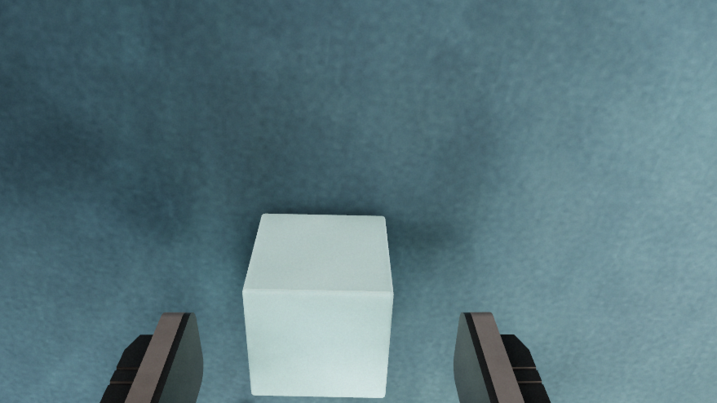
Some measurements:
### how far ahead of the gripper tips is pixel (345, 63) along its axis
4 cm forward.

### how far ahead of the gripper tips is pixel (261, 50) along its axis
4 cm forward.

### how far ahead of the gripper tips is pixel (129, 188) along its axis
4 cm forward.

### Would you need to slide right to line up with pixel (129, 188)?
no

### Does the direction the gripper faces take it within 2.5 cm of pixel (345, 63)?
no

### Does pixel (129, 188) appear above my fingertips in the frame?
Yes.

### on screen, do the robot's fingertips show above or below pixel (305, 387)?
Above.

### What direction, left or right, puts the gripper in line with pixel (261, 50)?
left

